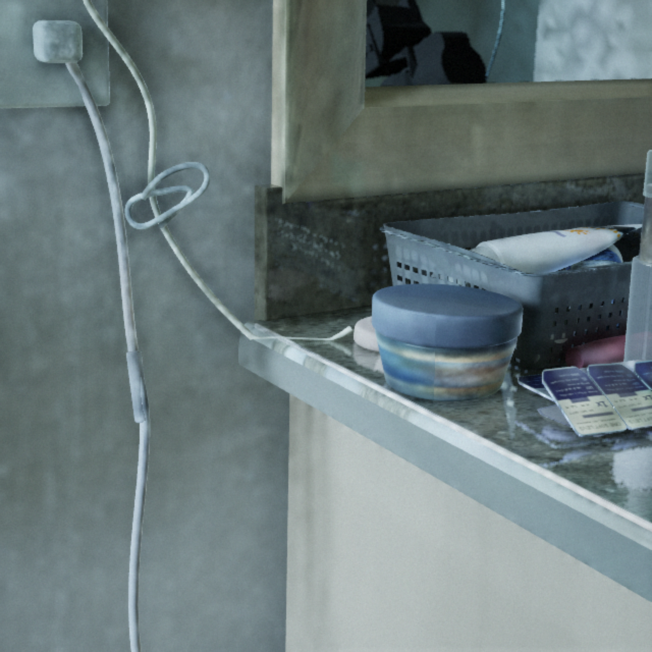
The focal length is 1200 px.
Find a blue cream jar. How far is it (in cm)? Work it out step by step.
Position in the image: (420, 326)
Endpoints: (376, 337), (514, 348)
Apparent span = sqrt((514 - 376)^2 + (348 - 337)^2) = 138 px
Actual span: about 7.2 cm
Depth = focal length * actual span / apparent span = 1200 * 7.2 / 138 = 62.6 cm
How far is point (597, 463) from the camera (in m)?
0.549
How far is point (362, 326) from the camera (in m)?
0.721
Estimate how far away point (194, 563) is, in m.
0.795
